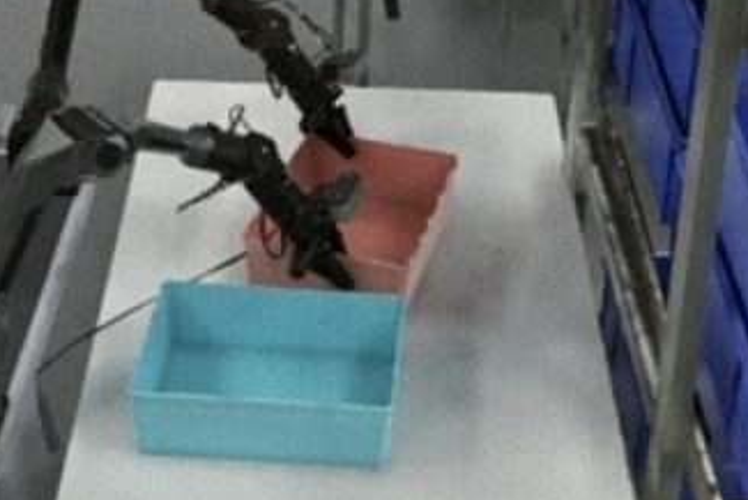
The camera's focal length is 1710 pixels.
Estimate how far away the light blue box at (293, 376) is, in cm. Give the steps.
Actual size: about 33.8 cm
Opposite edges: (135, 366), (395, 383)
Size in pixels = sqrt((395 - 135)^2 + (383 - 366)^2) = 261 px
Depth = focal length * actual size / size in pixels = 1710 * 33.8 / 261 = 221.4 cm
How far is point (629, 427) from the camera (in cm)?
282.0
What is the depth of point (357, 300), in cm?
225.5
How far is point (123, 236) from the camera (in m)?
2.50
